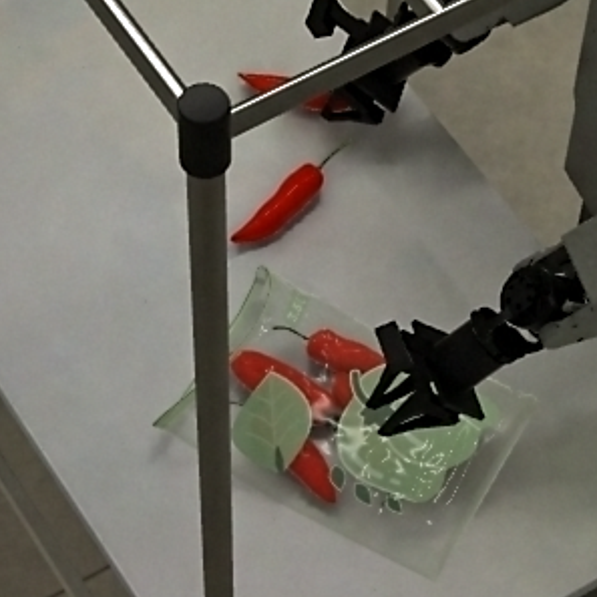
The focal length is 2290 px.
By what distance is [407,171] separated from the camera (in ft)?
8.517

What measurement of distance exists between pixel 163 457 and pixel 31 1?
647 mm

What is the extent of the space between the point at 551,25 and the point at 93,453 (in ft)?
5.155

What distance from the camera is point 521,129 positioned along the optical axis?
11.740 ft

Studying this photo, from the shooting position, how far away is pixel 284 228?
8.365 ft

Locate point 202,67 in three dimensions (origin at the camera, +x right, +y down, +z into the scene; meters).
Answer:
(-0.112, -0.269, 2.676)

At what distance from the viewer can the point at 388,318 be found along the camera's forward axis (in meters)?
2.485

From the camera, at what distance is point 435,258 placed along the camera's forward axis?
2.530 metres

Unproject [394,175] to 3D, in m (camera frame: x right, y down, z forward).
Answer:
(0.109, -0.138, 2.592)

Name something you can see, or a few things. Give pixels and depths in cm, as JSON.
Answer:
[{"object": "red pepper", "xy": [300, 185], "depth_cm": 253.1}]

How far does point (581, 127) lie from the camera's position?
98.98 inches

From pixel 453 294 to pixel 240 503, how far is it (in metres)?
0.349

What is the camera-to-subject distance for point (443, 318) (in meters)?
2.486

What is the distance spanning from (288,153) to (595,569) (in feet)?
2.012

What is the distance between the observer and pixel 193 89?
1.223 m
